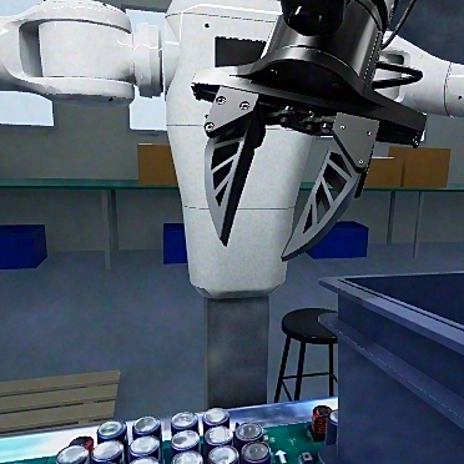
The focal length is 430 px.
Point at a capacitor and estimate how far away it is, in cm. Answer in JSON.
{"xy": [183, 440], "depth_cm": 51.9}
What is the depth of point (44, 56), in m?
0.540
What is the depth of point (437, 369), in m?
0.203
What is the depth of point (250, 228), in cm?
62.9
